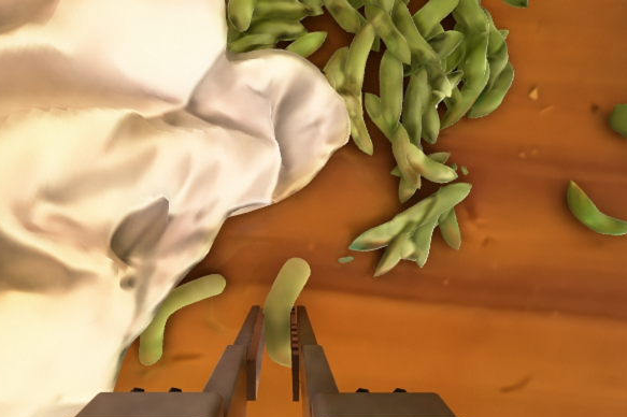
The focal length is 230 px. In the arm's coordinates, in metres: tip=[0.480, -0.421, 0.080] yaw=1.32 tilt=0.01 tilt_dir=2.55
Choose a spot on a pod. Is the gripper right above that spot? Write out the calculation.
Pod: pixel (497, 96)
Going straight down, the gripper lands at: (279, 298)
Offset right in the image ≈ 0.124 m
Offset up in the image ≈ 0.121 m
Image right, in the arm's axes = (cos(yaw), sin(yaw)) = (cos(1.32), sin(1.32)) = (0.248, 0.969)
Image up, in the arm's axes = (-sin(yaw), cos(yaw)) = (-0.969, 0.248)
Move = offset right × image right + offset up × image up = 0.124 × (0.248, 0.969) + 0.121 × (-0.969, 0.248) = (-0.086, 0.150) m
Goal = tip + move = (0.480, -0.421) + (-0.086, 0.150) = (0.394, -0.271) m
Length of the move = √((-0.086)² + 0.150²) = 0.173 m
Lined up (within 0.02 m)? 0.173 ≥ 0.02, so no
